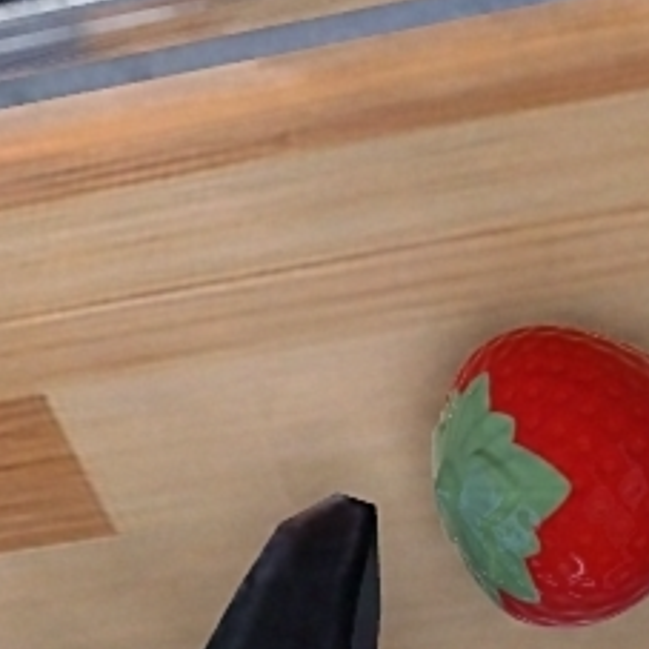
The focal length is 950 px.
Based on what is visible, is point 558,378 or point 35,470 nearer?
point 558,378

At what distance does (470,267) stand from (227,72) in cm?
4.3

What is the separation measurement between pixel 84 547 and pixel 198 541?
0.066 ft

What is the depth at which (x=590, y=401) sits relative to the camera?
112mm

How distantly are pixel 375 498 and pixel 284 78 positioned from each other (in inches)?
2.90

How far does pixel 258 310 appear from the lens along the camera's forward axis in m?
0.146

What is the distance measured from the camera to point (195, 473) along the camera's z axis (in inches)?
6.47

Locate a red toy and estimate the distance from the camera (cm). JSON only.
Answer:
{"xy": [598, 516], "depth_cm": 10.9}

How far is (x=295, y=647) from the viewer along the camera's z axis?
0.104 metres

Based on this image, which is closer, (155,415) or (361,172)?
(361,172)

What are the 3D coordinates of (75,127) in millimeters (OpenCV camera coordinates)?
(-33, -27, 134)

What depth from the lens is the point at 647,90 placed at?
12.0 cm

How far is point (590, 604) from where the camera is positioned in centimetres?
11.5

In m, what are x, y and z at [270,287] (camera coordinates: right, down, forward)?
(-0.008, -0.006, 0.143)

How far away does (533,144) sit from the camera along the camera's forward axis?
0.414 ft

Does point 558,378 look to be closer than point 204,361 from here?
Yes

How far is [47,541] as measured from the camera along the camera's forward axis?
6.95 inches

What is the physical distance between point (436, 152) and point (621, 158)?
0.026 m
